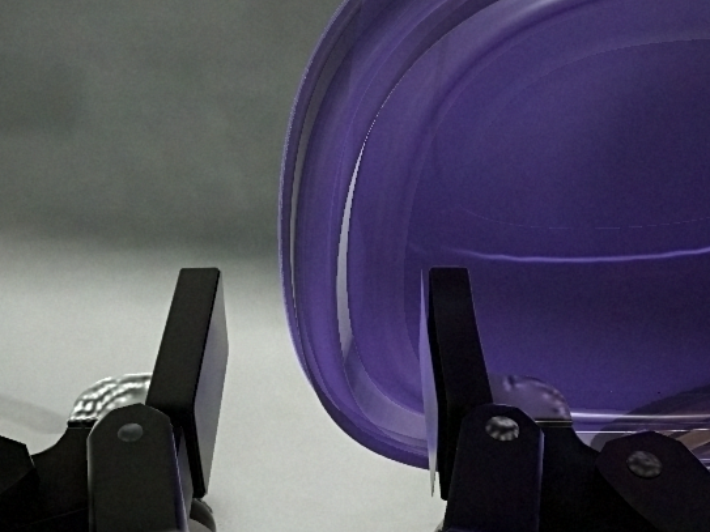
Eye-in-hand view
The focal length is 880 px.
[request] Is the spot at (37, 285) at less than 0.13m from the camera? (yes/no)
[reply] No
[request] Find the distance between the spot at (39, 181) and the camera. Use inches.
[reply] About 9.0in
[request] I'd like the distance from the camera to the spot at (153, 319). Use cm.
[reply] About 27.9cm
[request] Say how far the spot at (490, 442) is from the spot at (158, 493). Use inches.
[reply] About 1.8in
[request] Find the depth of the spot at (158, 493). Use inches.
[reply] About 4.4in
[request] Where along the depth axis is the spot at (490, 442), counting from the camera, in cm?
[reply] About 12.1cm
